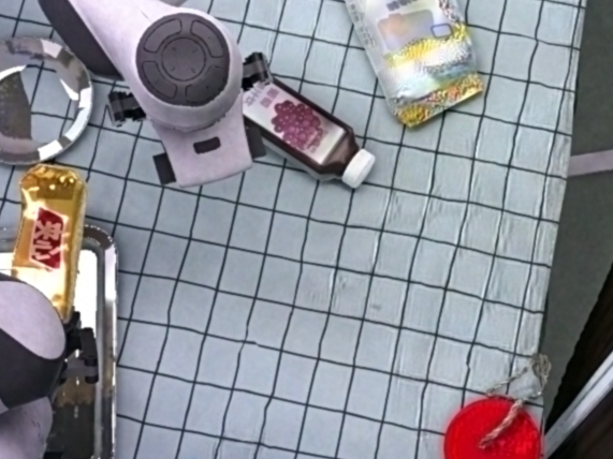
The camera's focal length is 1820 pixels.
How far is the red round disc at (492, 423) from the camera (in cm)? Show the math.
Actual size: about 8.1 cm
Opposite edges: (453, 419), (537, 428)
Size in the image = sqrt((537 - 453)^2 + (428 - 419)^2) = 84 px
Distance from the camera = focal length * actual size / size in the image = 1820 * 8.1 / 84 = 175.5 cm
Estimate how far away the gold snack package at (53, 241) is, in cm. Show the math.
Actual size: about 6.0 cm
Opposite edges: (17, 237), (81, 245)
Size in the image = sqrt((81 - 17)^2 + (245 - 237)^2) = 64 px
Distance from the camera = focal length * actual size / size in the image = 1820 * 6.0 / 64 = 170.6 cm
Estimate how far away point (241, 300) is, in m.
1.764
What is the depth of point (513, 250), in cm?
179.4
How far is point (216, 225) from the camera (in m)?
1.784
